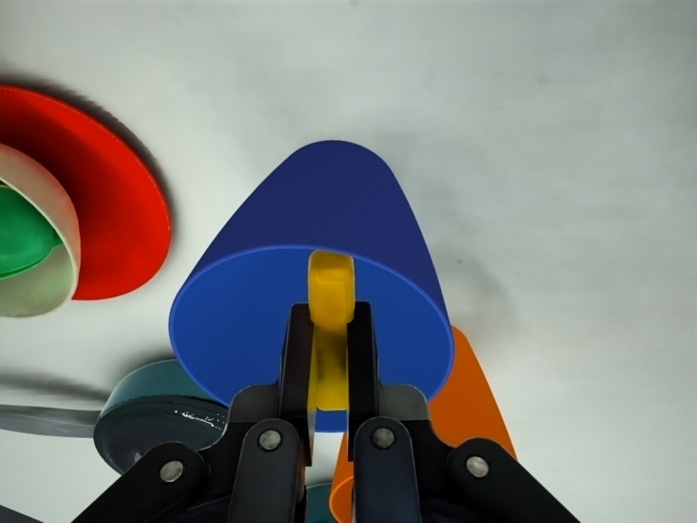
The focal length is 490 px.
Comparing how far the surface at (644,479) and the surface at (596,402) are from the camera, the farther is the surface at (644,479).
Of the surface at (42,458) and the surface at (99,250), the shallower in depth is the surface at (99,250).
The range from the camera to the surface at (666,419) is 10.8 inches.
